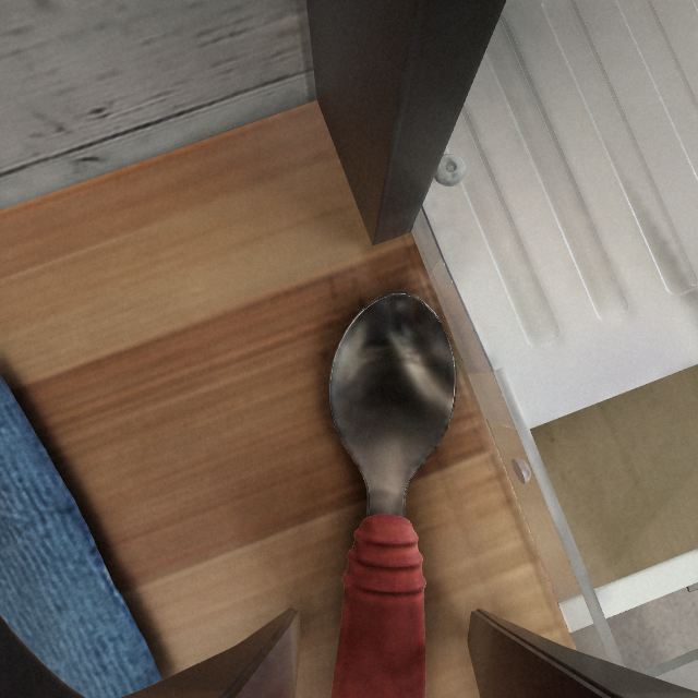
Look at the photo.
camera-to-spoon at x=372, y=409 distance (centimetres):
12.4
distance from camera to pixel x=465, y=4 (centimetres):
5.1
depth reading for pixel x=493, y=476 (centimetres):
12.6
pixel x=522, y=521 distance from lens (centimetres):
12.5
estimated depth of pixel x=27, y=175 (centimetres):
12.1
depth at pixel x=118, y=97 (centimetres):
10.7
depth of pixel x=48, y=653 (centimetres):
11.4
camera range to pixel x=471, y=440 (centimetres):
12.6
